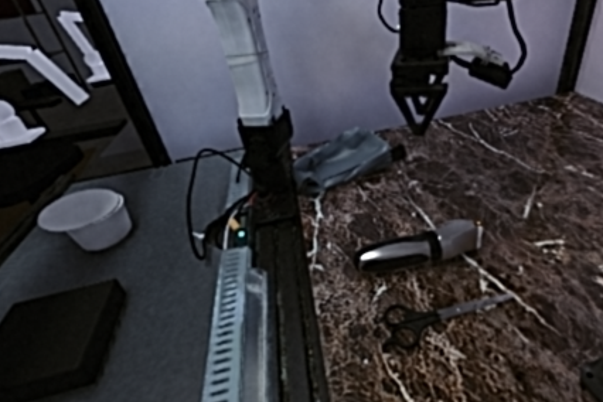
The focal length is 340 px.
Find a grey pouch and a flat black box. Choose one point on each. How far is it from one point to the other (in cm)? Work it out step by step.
Grey pouch: at (336, 157), depth ≈ 70.4 cm
Flat black box: at (62, 341), depth ≈ 37.9 cm
Difference across the image ≈ 37.5 cm
Depth difference = 70.4 − 37.9 = 32.5 cm
Straight-line distance = √(difference across the image² + depth difference²) = √(37.5² + 32.5²) = 49.6 cm
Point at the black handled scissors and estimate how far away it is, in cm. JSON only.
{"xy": [426, 320], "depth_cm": 38.0}
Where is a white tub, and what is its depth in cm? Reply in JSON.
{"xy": [88, 234], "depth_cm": 53.3}
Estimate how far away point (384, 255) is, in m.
0.431
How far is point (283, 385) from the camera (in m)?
0.353
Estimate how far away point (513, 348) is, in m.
0.349
